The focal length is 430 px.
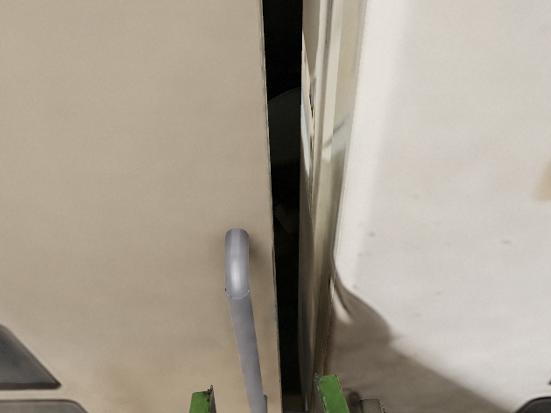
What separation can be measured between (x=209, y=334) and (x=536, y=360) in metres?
0.216

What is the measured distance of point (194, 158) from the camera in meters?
0.157

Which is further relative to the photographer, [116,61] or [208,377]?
[208,377]

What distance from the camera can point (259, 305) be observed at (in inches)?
9.14

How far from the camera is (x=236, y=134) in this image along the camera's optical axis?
0.492 feet

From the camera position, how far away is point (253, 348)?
0.213 metres

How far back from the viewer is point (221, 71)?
0.434 feet

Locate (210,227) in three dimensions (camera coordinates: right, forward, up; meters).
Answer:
(-0.028, 0.185, -0.009)

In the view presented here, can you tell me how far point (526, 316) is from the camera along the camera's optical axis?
0.816 ft

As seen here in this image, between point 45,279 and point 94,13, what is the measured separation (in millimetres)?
141

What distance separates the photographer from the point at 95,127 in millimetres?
145

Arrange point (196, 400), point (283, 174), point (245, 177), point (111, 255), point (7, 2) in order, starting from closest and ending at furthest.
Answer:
1. point (7, 2)
2. point (196, 400)
3. point (245, 177)
4. point (111, 255)
5. point (283, 174)

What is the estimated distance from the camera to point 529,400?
0.346 metres

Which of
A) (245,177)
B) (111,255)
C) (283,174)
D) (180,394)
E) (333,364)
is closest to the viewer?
(245,177)

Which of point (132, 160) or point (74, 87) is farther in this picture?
point (132, 160)

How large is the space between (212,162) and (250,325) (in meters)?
0.080

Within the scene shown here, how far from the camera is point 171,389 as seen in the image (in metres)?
0.313

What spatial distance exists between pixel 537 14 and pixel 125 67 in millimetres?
119

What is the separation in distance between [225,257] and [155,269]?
0.046 meters

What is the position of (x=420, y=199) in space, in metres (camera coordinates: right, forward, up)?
(0.058, 0.177, 0.003)

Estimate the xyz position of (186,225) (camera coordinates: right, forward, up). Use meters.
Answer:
(-0.038, 0.183, -0.008)

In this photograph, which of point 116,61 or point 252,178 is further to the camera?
point 252,178

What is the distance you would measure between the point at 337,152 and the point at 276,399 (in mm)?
226
